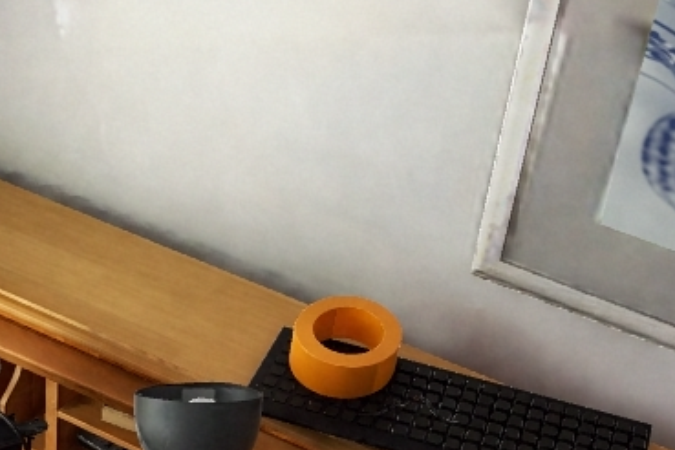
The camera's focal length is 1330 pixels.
<question>will need to grip the orange tape roll located at x=383, y=330, how wide is it
A rough figure will do. Write numbers in words.</question>
<answer>Eleven centimetres</answer>
<question>Depth reading at the black desk lamp? A rough figure will do. Write numbers in words.</question>
<answer>One hundred twenty-six centimetres</answer>
<question>What's the z-distance of the orange tape roll located at x=383, y=330 from the camera? A rough figure will do. Write numbers in words.</question>
<answer>One hundred forty-seven centimetres</answer>
